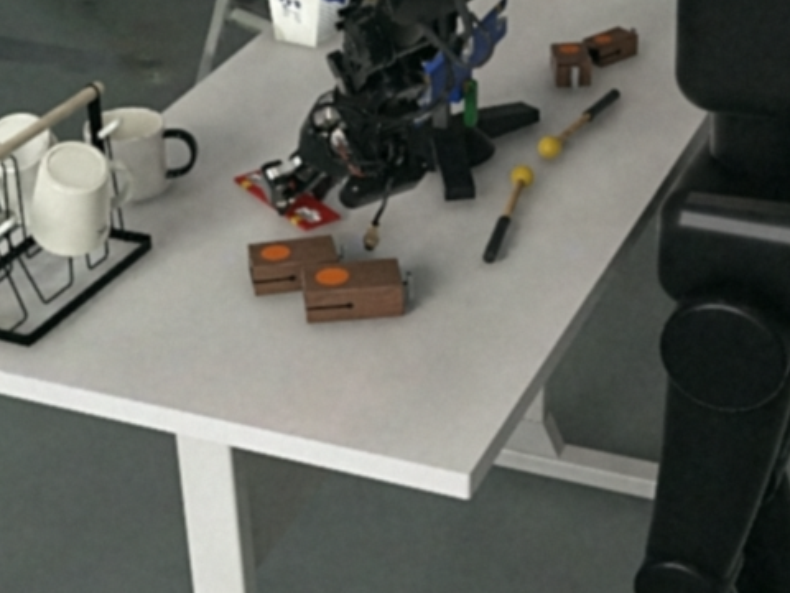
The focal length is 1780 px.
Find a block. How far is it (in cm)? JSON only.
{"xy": [278, 257], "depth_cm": 172.4}
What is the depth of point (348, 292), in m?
1.658
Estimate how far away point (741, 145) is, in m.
1.715
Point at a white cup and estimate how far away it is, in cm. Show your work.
Location: (81, 180)
Endpoints: (50, 252), (99, 150)
Apparent size = √((99 − 50)² + (252 − 150)²) = 113 px
Actual size ≈ 11.1 cm
Depth = focal length × actual size ÷ apparent size = 1780 × 11.1 ÷ 113 = 174.8 cm
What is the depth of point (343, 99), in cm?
168.3
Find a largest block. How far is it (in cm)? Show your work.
Location: (353, 284)
Endpoints: (303, 294), (412, 285)
Apparent size = √((412 − 303)² + (294 − 285)²) = 109 px
Actual size ≈ 10.8 cm
Depth = focal length × actual size ÷ apparent size = 1780 × 10.8 ÷ 109 = 176.4 cm
